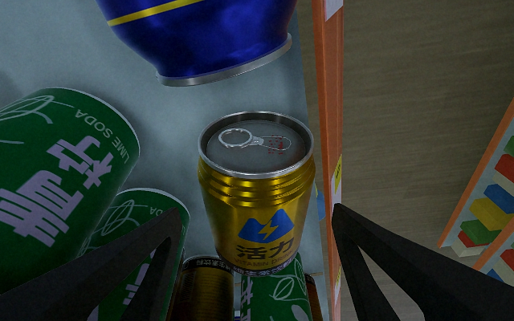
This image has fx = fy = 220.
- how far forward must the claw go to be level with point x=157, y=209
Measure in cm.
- 3.6 cm
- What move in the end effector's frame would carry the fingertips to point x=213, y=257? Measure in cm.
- 4.9 cm left, 13.4 cm down, 8.0 cm forward
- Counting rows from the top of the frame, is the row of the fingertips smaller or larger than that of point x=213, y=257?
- smaller
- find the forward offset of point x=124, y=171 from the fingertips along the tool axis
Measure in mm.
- 21 mm
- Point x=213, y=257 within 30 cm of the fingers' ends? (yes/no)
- yes
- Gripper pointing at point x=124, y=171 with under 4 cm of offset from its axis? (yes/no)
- no
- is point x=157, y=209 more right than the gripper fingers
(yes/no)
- no
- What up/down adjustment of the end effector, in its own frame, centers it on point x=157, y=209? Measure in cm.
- 2.8 cm down
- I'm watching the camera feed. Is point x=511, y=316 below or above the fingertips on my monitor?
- below
